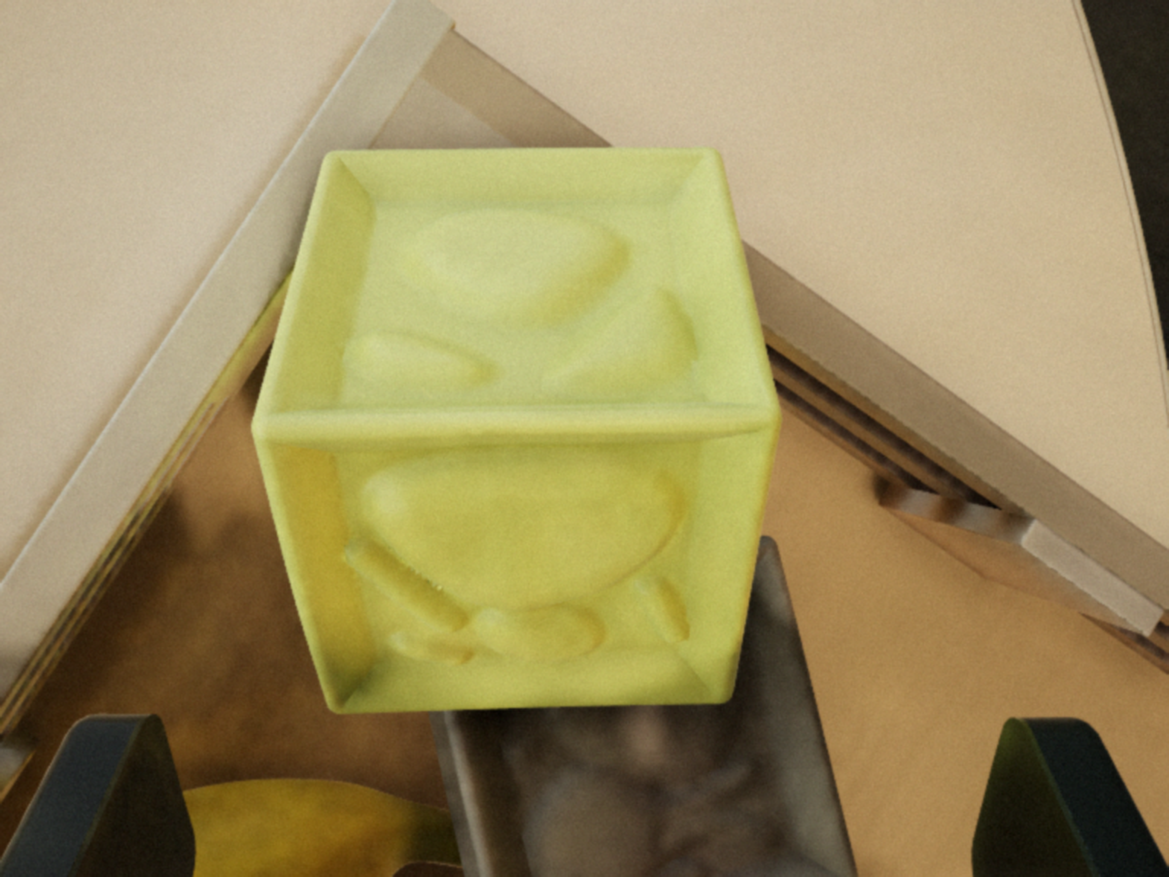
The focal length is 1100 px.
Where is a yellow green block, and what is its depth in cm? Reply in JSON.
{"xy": [515, 410], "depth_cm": 11.1}
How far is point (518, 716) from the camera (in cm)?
15.8
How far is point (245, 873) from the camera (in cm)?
17.5
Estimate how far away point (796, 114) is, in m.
0.222
